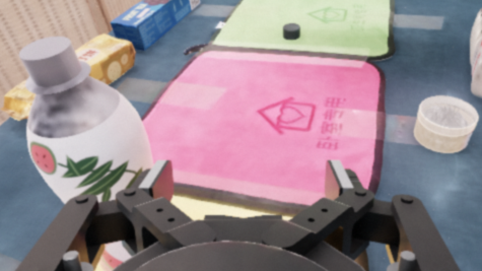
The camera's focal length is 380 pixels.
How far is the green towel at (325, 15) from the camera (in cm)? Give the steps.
Actual size: about 37.5 cm
Endpoints: (236, 6), (441, 28)
Size in the image = sqrt((441 - 236)^2 + (28 - 6)^2) = 206 px
Distance from the camera = focal length * actual size / size in the image = 380 * 37.5 / 206 = 69.2 cm
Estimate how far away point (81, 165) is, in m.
0.21
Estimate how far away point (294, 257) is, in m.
0.09
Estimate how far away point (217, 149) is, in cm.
43.6
